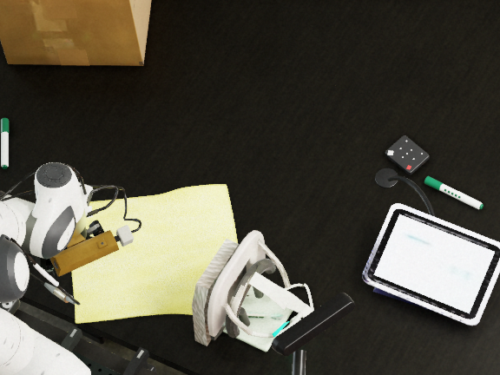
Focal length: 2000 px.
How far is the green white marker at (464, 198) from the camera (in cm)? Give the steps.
Physical size ≈ 10.5 cm
Edges: (440, 186), (482, 207)
Size in pixels = √((482 - 440)² + (207 - 186)²) = 47 px
Depth = focal length · physical size / size in pixels = 2000 · 10.5 / 47 = 446.8 cm
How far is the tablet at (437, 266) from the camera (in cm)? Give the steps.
Physical size ≈ 27.4 cm
Edges: (375, 243), (492, 288)
Size in pixels = √((492 - 375)² + (288 - 243)²) = 125 px
Depth = focal length · physical size / size in pixels = 2000 · 27.4 / 125 = 438.4 cm
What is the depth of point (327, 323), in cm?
364.7
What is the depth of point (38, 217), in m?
3.828
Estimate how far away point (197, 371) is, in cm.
426.8
